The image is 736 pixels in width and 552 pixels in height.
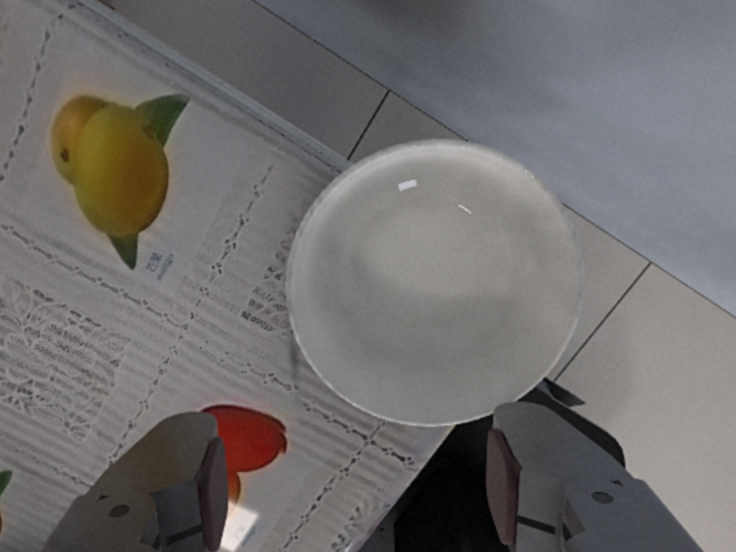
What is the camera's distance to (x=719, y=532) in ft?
3.805

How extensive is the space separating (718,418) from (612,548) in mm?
1205

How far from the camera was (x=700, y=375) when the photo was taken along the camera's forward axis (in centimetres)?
108.3

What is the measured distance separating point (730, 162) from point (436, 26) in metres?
0.231

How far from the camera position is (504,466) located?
0.158 metres

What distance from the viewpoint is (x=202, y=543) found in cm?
14.9

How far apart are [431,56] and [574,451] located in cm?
47.1

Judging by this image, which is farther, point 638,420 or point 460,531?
point 638,420

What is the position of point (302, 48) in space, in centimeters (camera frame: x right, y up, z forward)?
(-12.0, 40.1, 96.2)

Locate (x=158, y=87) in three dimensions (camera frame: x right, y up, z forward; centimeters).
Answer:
(-10.8, 9.6, 27.2)

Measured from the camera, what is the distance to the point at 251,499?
323 millimetres

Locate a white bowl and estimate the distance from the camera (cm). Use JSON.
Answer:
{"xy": [447, 279], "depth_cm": 28.3}

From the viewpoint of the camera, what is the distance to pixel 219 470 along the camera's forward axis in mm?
167

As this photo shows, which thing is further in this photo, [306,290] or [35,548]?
[35,548]

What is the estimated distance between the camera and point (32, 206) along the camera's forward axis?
0.286 meters

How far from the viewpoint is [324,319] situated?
0.266m

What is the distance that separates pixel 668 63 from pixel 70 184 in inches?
12.14

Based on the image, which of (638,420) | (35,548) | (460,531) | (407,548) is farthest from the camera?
(638,420)
